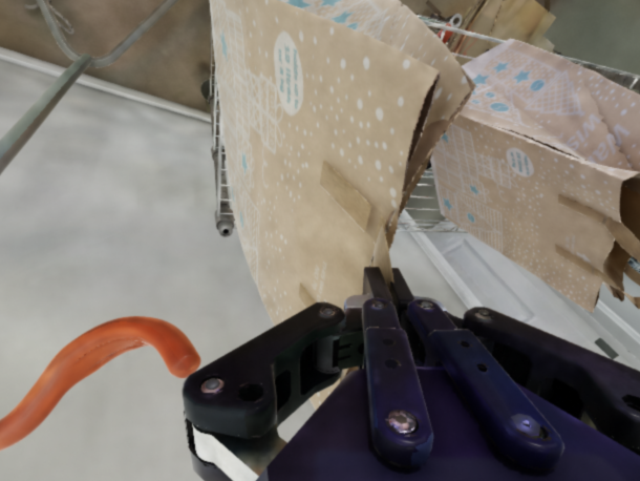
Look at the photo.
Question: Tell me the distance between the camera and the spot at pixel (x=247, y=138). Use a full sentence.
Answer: The camera is separated from the spot at pixel (x=247, y=138) by 13.6 inches.

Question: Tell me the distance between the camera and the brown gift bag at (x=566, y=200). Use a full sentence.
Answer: The camera is separated from the brown gift bag at (x=566, y=200) by 17.4 inches.

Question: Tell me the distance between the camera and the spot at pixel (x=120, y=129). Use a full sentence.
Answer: The camera is separated from the spot at pixel (x=120, y=129) by 42.5 inches.

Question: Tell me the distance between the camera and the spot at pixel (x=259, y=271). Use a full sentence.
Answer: The camera is separated from the spot at pixel (x=259, y=271) by 15.4 inches.

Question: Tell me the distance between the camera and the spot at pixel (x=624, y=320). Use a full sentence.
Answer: The camera is separated from the spot at pixel (x=624, y=320) by 58.5 inches.

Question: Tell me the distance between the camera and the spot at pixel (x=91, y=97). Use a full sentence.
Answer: The camera is separated from the spot at pixel (x=91, y=97) by 46.5 inches.

